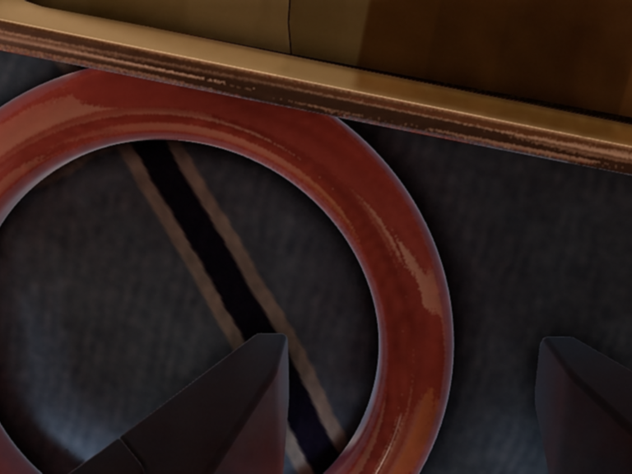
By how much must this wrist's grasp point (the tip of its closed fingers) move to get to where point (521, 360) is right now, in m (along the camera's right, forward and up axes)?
(0.017, 0.009, 0.000)

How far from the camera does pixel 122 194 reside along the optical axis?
4.62 inches

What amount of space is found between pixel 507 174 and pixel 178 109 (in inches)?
1.84

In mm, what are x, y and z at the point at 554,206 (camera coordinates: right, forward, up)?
(34, 116, 4)

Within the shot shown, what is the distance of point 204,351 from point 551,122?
0.208ft

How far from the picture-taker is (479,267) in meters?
0.117

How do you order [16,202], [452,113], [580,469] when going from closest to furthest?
1. [452,113]
2. [580,469]
3. [16,202]

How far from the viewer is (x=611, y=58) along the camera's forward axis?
0.348 ft

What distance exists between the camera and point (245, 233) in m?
0.118

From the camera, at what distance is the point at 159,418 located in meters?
0.081

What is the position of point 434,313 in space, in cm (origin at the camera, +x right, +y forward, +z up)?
(1.6, 10.8, -1.0)

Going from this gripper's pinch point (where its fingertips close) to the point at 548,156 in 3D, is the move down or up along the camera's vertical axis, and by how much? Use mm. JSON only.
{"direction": "up", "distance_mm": 25}

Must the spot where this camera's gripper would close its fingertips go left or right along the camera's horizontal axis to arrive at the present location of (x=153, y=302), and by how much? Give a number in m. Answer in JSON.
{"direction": "left", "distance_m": 0.037}

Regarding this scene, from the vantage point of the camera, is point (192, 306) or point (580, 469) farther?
point (192, 306)

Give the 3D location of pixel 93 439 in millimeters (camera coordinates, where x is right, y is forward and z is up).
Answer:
(-34, 127, -31)

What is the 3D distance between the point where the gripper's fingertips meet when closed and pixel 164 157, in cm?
4.6

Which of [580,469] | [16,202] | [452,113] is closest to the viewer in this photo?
[452,113]

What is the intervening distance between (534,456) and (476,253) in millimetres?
33

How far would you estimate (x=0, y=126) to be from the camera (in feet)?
0.348

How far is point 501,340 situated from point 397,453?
0.076ft

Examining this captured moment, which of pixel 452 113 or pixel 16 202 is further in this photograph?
pixel 16 202

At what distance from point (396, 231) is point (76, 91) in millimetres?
45

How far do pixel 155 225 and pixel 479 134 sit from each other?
0.067m

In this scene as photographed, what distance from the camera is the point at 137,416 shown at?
0.411ft

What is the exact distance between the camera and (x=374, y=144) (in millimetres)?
115

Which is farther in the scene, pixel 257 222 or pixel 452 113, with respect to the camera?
pixel 257 222

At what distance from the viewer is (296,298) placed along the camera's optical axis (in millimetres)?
120
